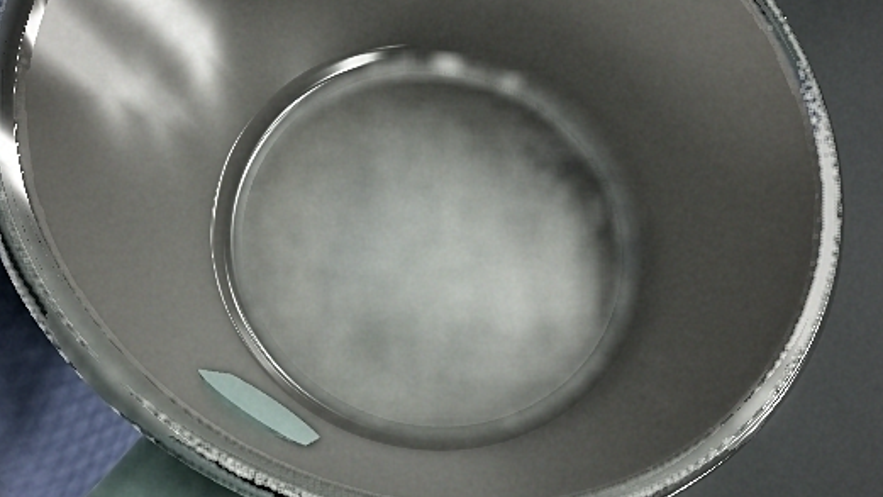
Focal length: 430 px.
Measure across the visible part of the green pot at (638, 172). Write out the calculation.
Physical span ≈ 14.7 cm
Opposite edges: (6, 271), (840, 271)
Span in the image = 840 - 6 = 834 px
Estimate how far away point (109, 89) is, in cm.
8.9
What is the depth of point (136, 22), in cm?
9.4
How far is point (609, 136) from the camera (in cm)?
18.6
